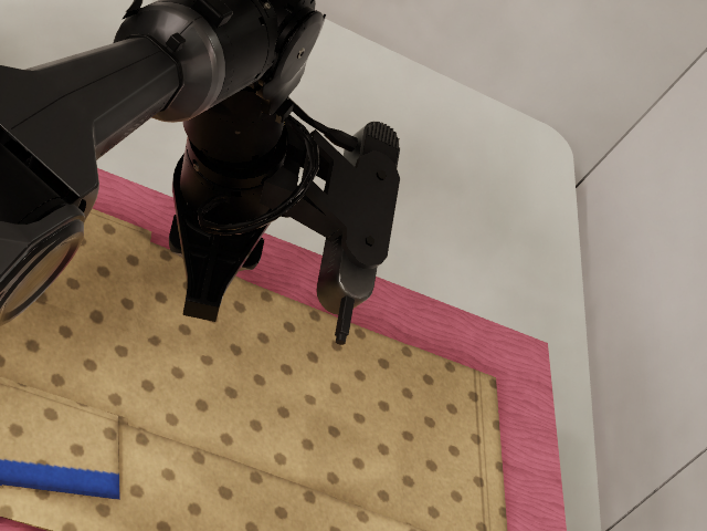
Can you tell how far the spot at pixel (149, 72) is from the camera?

77.3 cm

Which is more close to camera, the spot at pixel (84, 122) or the spot at pixel (175, 375)?

the spot at pixel (84, 122)

Depth-wise, how much farther is the spot at pixel (261, 497) than the spot at pixel (37, 92)?

29.9 cm

Could you check if the spot at pixel (145, 152) is closer to the camera than 220 cm? True or false?

true

What's the depth of the spot at pixel (312, 340) in this frame?

111.9 cm

Could you work out the distance between the spot at pixel (37, 92) and the spot at pixel (84, 122)?

2.3 cm

For the log: distance between the spot at pixel (312, 340) and the spot at pixel (145, 152)?

26.4 cm

